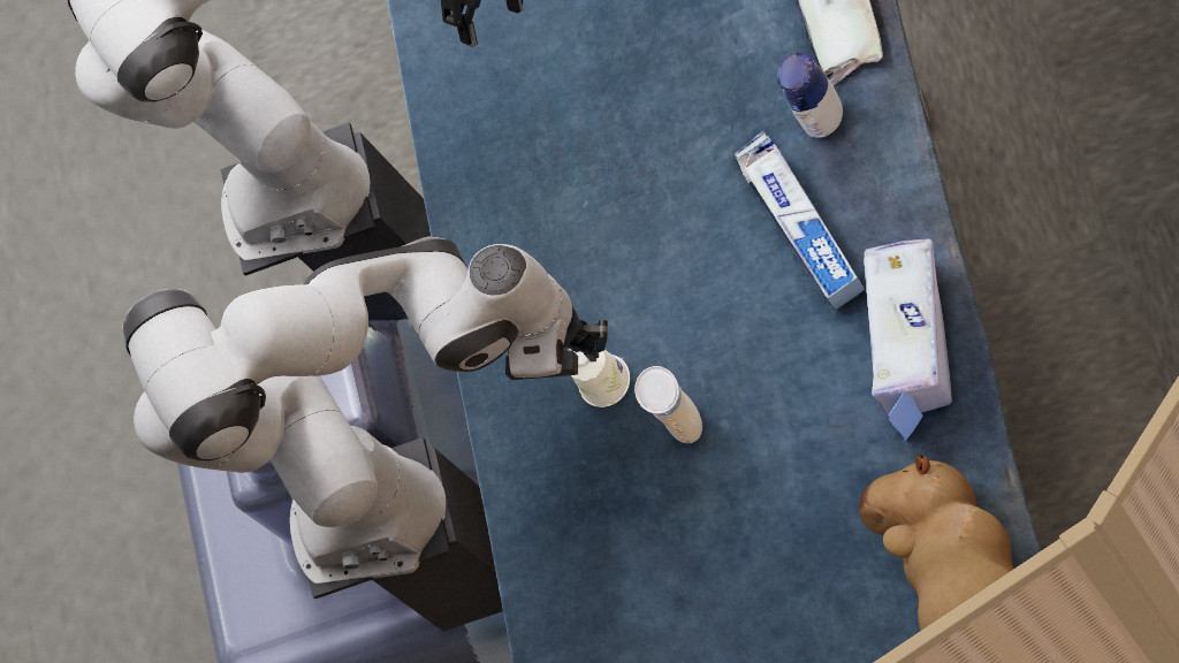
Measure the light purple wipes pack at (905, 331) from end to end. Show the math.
Actual size ≈ 24.4 cm
Endpoints: (896, 243), (915, 428)
Size in pixels = √((915 − 896)² + (428 − 243)²) = 186 px
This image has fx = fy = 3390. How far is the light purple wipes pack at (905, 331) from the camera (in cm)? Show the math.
Distance = focal length × actual size ÷ size in pixels = 3390 × 24.4 ÷ 186 = 444.7 cm
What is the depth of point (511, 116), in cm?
477.6
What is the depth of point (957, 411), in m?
4.43
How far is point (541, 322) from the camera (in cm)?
427.7
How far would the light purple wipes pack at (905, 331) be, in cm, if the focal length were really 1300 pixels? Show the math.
Distance = focal length × actual size ÷ size in pixels = 1300 × 24.4 ÷ 186 = 170.5 cm
